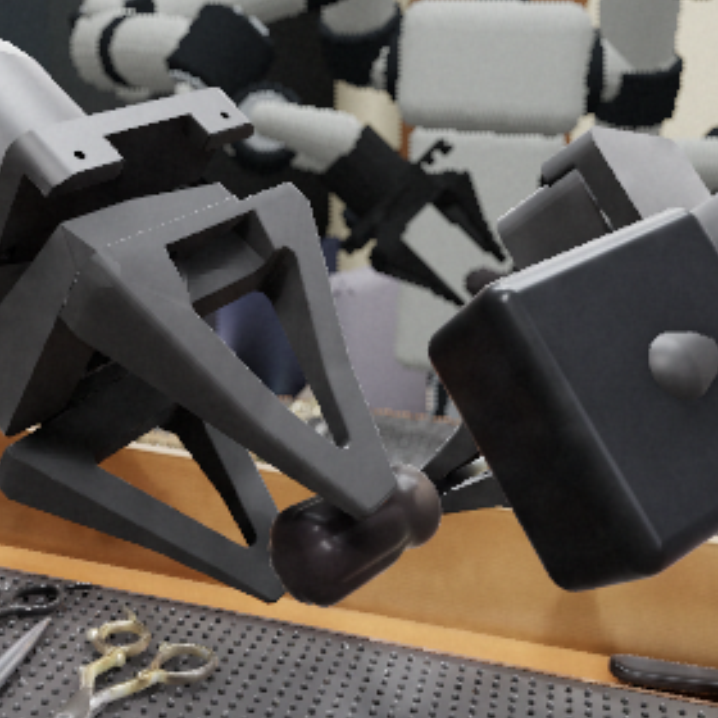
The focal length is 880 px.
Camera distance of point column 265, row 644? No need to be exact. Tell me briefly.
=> Estimated at 42 centimetres.
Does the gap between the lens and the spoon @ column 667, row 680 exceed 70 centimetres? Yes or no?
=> no
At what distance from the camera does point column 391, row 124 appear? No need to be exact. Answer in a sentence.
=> Its depth is about 43 centimetres.
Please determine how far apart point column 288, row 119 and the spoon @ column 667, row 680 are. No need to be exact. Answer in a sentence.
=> It comes to 32 centimetres.
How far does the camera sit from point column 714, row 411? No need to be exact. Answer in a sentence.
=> It's about 12 centimetres away.
